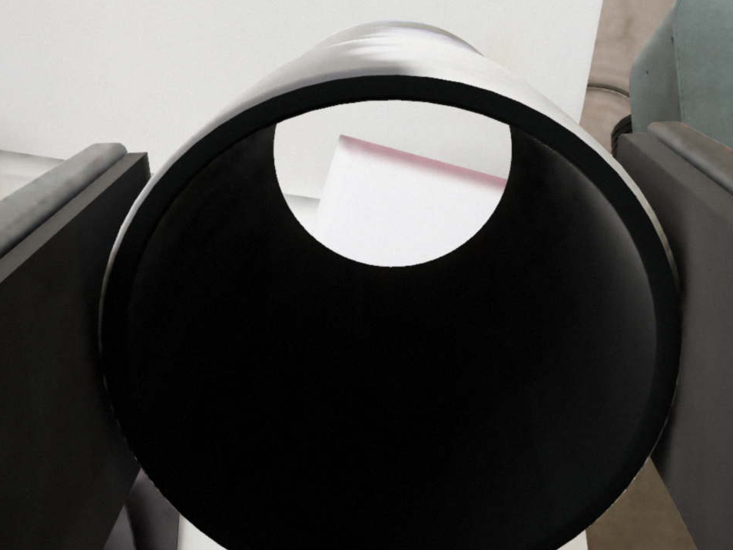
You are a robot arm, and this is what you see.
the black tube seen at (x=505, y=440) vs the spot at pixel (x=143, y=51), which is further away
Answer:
the spot at pixel (x=143, y=51)
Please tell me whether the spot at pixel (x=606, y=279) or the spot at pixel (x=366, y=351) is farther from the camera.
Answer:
the spot at pixel (x=366, y=351)
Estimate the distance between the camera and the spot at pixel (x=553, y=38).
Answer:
around 278 mm
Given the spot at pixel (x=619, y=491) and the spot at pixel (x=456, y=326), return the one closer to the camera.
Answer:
the spot at pixel (x=619, y=491)
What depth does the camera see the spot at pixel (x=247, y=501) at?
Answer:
around 83 mm
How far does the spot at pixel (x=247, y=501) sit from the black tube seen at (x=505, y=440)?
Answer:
around 30 mm
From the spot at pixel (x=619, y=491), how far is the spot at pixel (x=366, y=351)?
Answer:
around 53 mm
